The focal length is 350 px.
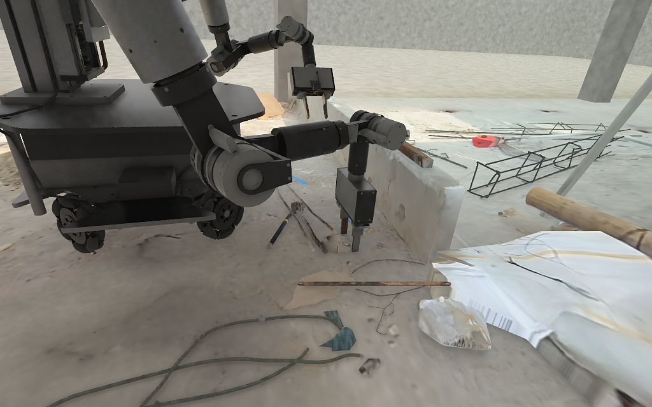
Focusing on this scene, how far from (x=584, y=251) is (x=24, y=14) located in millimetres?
1193

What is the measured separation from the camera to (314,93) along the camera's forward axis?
3.854 ft

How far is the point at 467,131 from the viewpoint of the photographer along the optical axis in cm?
187.7

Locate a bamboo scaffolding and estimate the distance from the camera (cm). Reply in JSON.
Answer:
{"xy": [551, 200], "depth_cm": 89.3}

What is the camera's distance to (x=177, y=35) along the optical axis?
386mm

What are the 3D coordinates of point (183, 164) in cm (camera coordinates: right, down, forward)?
(-34.4, -9.5, 84.8)

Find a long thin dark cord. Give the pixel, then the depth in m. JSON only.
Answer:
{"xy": [183, 365], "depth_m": 0.547}

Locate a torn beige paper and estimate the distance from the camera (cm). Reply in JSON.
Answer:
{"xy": [310, 291], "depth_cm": 72.1}

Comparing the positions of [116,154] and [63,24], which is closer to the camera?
[63,24]

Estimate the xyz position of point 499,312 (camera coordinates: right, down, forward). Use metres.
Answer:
(0.324, 0.204, 0.656)

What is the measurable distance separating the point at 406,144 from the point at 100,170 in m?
0.74

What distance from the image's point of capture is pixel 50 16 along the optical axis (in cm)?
65.2

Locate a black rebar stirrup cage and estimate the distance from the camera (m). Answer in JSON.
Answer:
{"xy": [542, 161], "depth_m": 1.261}

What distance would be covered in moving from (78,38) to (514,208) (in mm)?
1223

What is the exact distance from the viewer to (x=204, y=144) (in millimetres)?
472

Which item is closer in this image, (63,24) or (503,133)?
(63,24)

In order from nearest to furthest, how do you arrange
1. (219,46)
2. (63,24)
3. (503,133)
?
(63,24) → (219,46) → (503,133)

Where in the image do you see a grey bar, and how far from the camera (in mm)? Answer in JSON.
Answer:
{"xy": [593, 151], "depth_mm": 969}

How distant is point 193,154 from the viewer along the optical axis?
0.53m

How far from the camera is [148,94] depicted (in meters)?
0.84

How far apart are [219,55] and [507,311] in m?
1.24

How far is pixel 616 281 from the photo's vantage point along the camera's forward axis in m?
0.65
